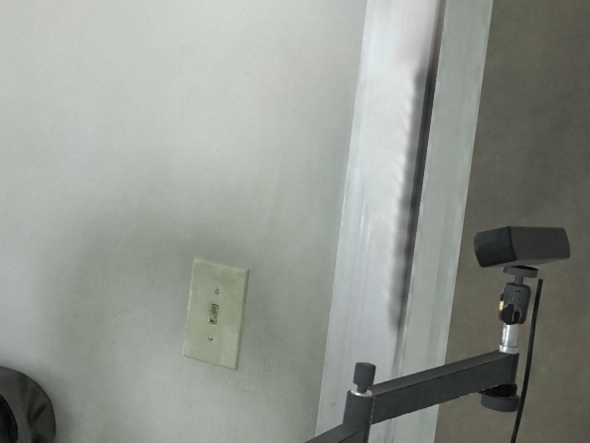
> Which one is less deep in the scene, pixel (468, 226) or pixel (187, 77)?
A. pixel (187, 77)
B. pixel (468, 226)
A
> distance camera pixel (108, 47)
A. 249 centimeters
B. 739 centimeters
C. 429 centimeters
D. 144 centimeters
D
> Measure how much further back pixel (104, 209) is relative to pixel (404, 94).
A. 23 centimeters
B. 50 centimeters
C. 10 centimeters
A
> camera to the light switch seen at (224, 345) distance pls
A. 138 centimeters
B. 68 centimeters
A
> Depth to pixel (458, 33), please.
A. 37 centimeters
B. 68 centimeters
C. 229 centimeters
D. 125 centimeters
D
> What's the range from the camera to pixel (305, 95)?
A. 341 centimeters
B. 131 centimeters
C. 82 centimeters
D. 212 centimeters
B
